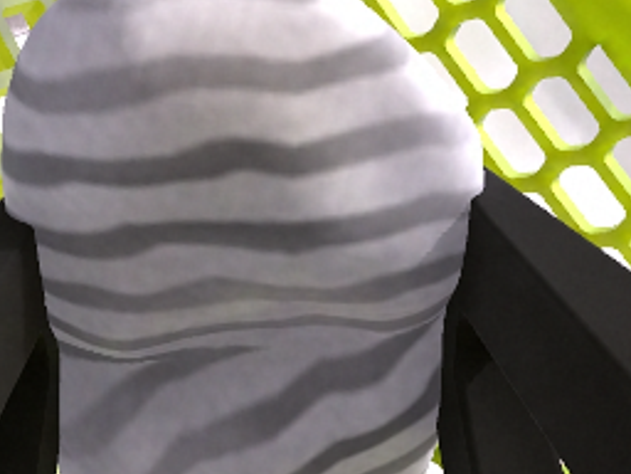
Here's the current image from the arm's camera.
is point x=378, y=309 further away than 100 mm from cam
no
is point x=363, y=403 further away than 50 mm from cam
yes
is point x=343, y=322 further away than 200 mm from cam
no
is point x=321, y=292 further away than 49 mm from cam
yes
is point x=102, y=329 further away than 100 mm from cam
no
